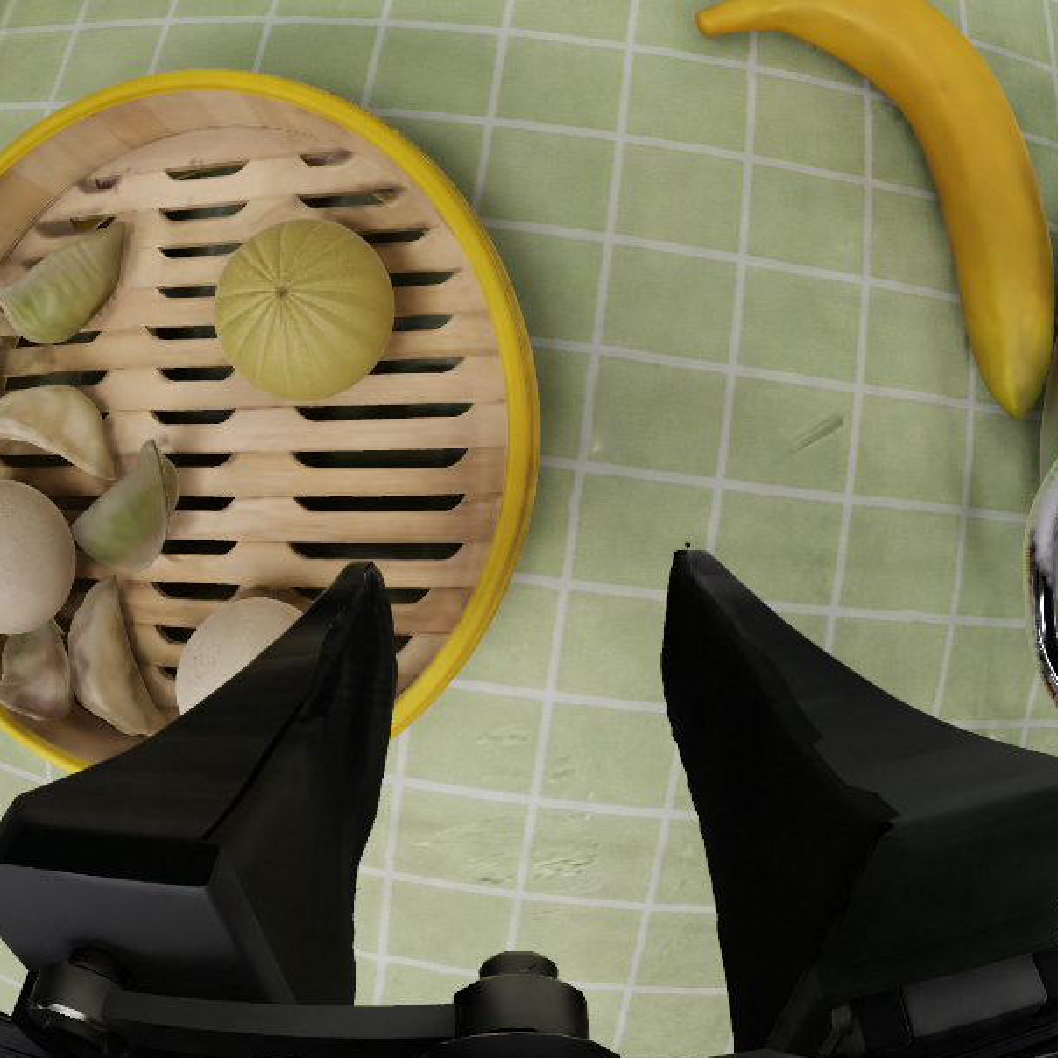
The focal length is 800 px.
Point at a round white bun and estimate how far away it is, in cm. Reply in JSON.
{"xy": [13, 552], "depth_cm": 20.2}
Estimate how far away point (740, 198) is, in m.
0.272
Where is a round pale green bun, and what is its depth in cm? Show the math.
Pixel: (335, 305)
Edges: (303, 219), (303, 401)
Size in the image = 401 - 219 = 182 px
Actual size: about 5.1 cm
Distance = focal length * actual size / size in the image = 800 * 5.1 / 182 = 22.4 cm
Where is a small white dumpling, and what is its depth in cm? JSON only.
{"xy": [23, 414], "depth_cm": 21.7}
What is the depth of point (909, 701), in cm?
25.6
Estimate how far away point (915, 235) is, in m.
0.270
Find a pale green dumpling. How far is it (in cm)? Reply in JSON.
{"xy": [84, 284], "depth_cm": 22.9}
